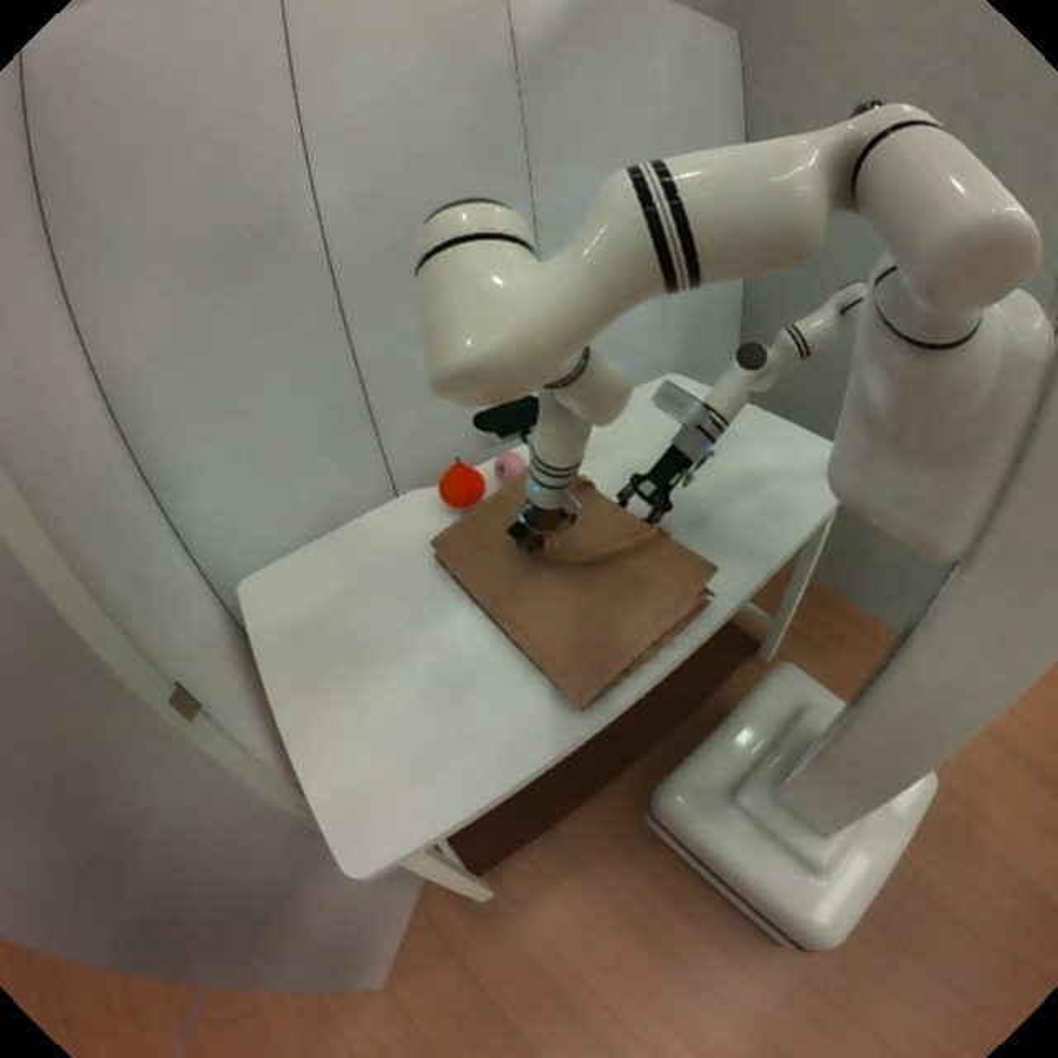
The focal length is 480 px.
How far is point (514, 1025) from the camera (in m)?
0.675
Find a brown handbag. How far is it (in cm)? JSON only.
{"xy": [619, 604], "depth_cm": 61.9}
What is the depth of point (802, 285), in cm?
112.3
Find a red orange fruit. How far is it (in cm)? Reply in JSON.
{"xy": [467, 483], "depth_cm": 84.0}
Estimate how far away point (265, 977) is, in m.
0.421
